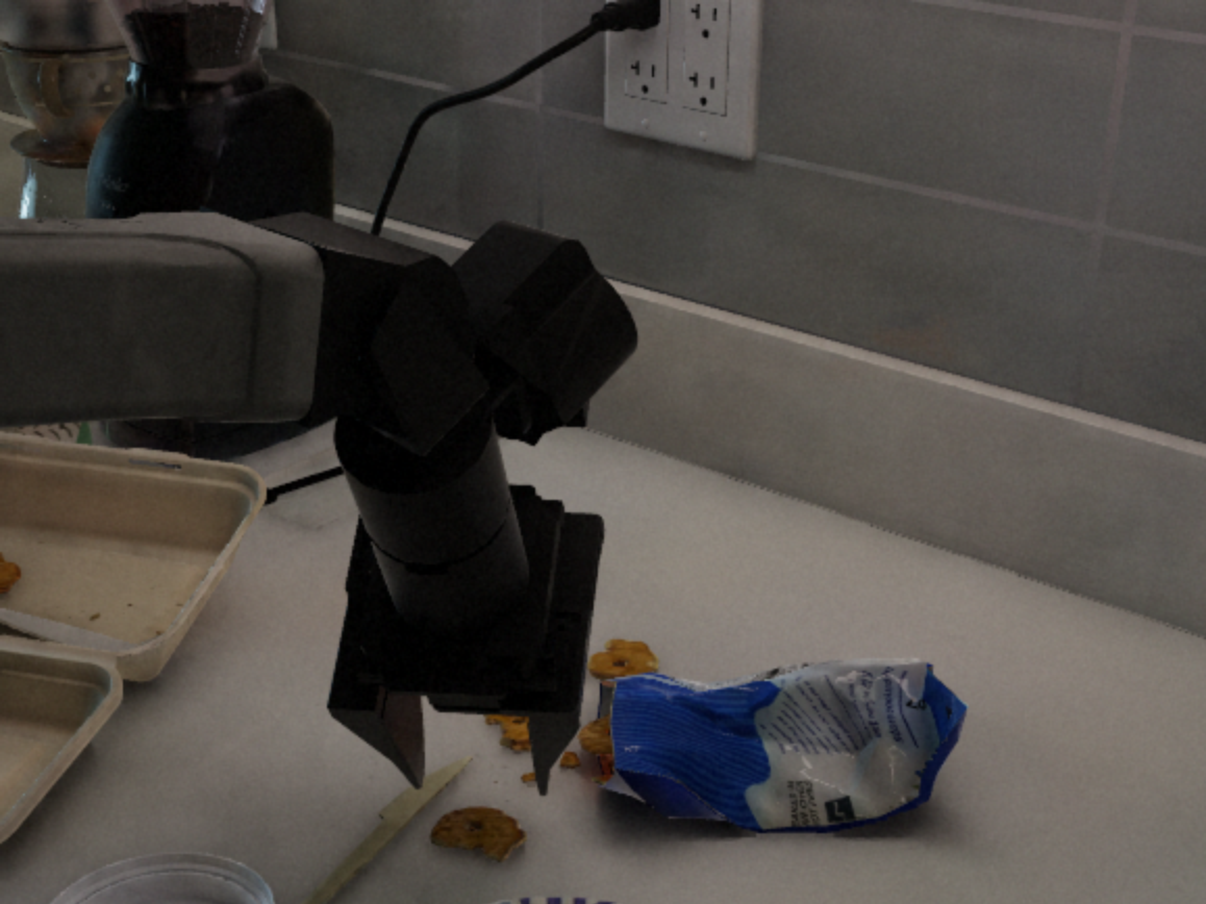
The maximum extent of the blue white snack bag seen at (875, 736) is roughly 17.2 centimetres.
